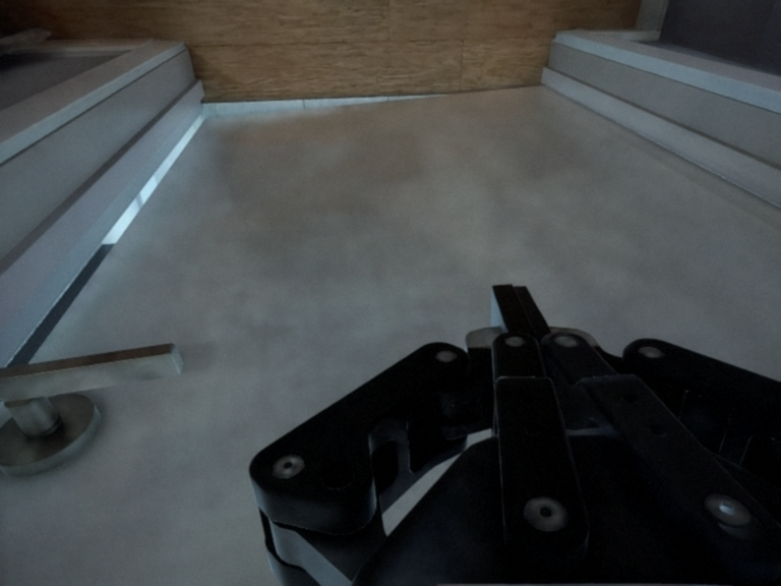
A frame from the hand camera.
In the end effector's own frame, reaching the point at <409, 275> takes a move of 3.4 centimetres left, 11.1 centimetres down and 31.9 centimetres forward.
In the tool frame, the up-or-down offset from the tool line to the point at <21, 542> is 18.0 centimetres down.
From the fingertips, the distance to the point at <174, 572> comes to 24.2 centimetres.
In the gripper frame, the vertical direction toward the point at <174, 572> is down.
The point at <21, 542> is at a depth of 29.0 centimetres.
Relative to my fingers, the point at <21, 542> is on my left.
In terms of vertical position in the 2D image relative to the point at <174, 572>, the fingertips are further up.
